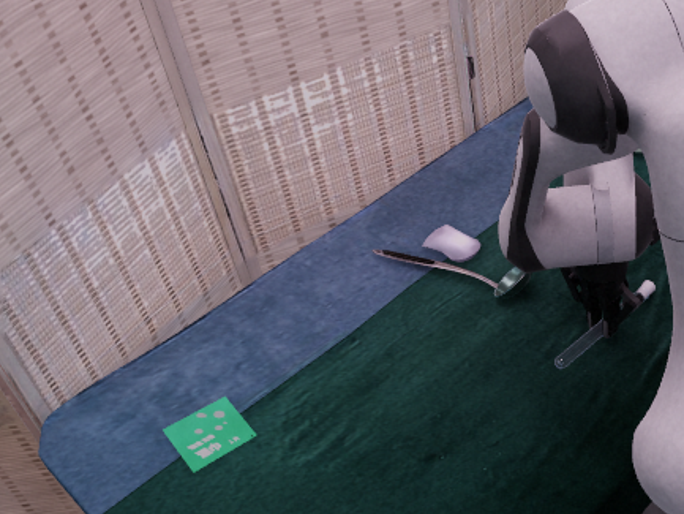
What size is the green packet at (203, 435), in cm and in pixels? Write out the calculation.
True span ≈ 9.8 cm
Opposite edges: (178, 450), (239, 415)
Apparent span = sqrt((239 - 178)^2 + (450 - 415)^2) = 70 px
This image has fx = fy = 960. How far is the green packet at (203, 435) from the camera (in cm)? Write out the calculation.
Distance = focal length * true span / apparent span = 960 * 9.8 / 70 = 134.4 cm
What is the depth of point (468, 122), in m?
1.846
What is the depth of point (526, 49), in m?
0.780
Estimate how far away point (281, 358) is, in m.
1.469
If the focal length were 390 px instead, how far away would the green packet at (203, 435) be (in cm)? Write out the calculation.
Distance = focal length * true span / apparent span = 390 * 9.8 / 70 = 54.6 cm
